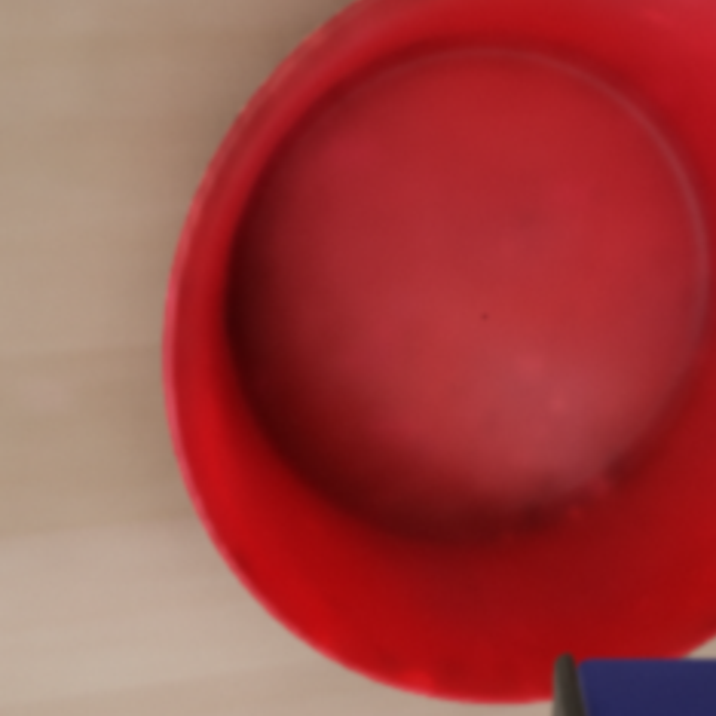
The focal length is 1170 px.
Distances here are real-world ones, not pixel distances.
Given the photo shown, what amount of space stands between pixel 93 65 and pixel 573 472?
115mm

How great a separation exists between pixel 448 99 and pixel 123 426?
8.2 cm

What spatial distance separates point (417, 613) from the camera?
0.201 meters

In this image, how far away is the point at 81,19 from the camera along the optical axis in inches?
7.69

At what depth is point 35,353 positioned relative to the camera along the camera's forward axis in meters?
0.207

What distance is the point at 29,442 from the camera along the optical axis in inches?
8.27

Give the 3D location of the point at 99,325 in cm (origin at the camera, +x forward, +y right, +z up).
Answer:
(20.8, -4.5, 0.5)

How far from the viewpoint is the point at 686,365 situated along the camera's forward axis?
0.227 metres

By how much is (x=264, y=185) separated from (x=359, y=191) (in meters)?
0.017

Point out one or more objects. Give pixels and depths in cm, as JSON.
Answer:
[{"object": "red bowl", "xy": [432, 249], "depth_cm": 21.2}]

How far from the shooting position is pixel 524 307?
0.218 metres

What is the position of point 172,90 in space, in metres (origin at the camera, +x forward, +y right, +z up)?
(0.201, -0.030, 0.044)

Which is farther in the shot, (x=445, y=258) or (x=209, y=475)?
(x=445, y=258)

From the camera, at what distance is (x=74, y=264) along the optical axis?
0.204 m

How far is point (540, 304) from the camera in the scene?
0.219 meters

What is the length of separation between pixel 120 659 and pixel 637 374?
0.374ft
